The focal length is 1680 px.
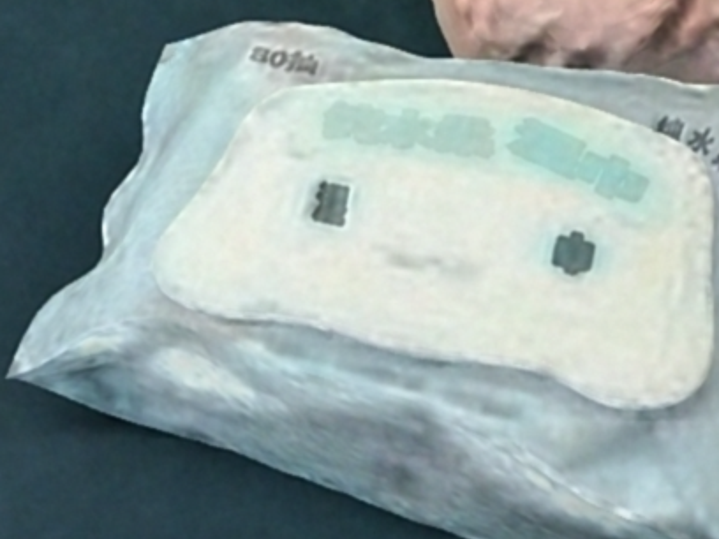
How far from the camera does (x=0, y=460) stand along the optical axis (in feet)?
1.373

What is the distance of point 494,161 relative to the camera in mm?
374

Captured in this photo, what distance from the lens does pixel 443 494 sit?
0.374 metres

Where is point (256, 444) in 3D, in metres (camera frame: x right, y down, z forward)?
(-0.025, 0.042, 0.399)

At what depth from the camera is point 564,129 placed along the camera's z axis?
37.5 centimetres

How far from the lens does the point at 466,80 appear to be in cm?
39.3

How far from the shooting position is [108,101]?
1.537 ft

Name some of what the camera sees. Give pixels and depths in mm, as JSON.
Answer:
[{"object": "wet wipes pack", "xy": [598, 363], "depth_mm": 346}]

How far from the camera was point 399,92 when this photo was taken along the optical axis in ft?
1.269

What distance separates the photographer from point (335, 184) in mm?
378

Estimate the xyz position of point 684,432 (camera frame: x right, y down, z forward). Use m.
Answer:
(0.067, 0.034, 0.347)
